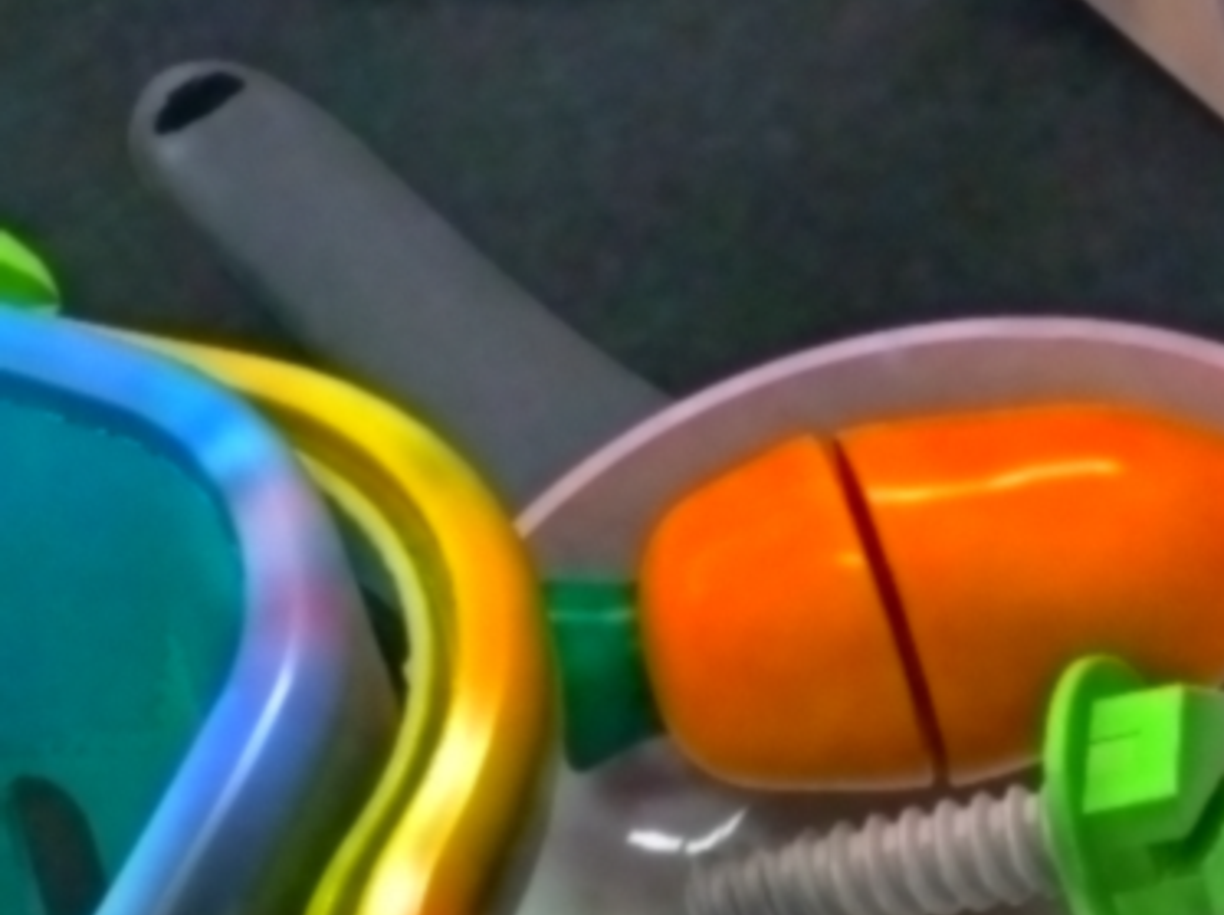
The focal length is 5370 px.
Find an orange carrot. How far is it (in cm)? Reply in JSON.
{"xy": [789, 582], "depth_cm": 55.4}
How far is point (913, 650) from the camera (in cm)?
55.9
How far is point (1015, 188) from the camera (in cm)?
65.6
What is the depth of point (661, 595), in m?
0.559
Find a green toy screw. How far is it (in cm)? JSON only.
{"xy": [1150, 769], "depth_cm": 53.5}
